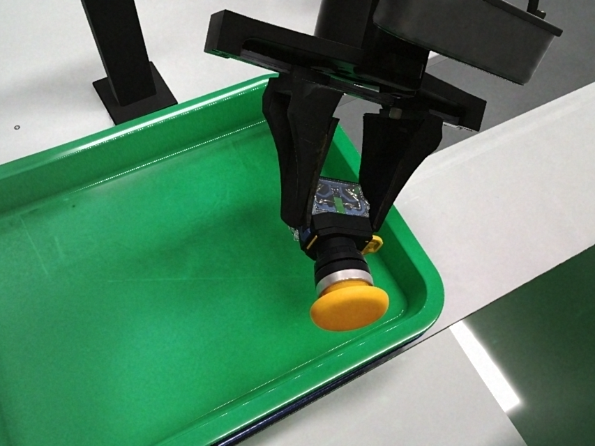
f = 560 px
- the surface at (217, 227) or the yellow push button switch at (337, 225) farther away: surface at (217, 227)
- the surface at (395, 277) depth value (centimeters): 42
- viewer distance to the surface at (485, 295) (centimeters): 45
